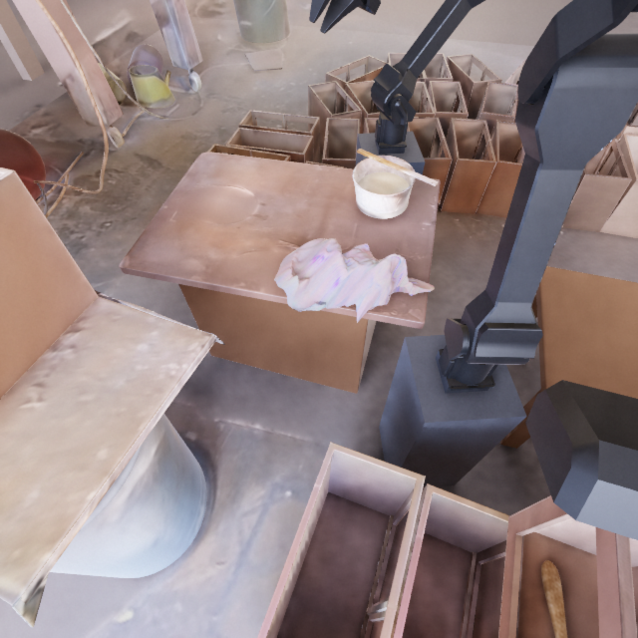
### I need to know: is the crumpled cloth at pixel column 309, row 285 over 1000 millimetres from the camera?
No

### Quick one: depth of the white round container at pixel column 377, row 197 (mm)? Number only.
716

### What's the depth to the brown box at pixel column 466, row 198 (mm)? Number only.
1321

### From the camera, how far is pixel column 437, row 469 (mm)? Number only.
712

### What's the range from the camera to the flat board at pixel column 119, row 379 (mm)? Number only.
474

### What's the depth to pixel column 600, row 419 (mm)? Number only.
142

### the depth at pixel column 573, row 372 (mm)? Number only.
701

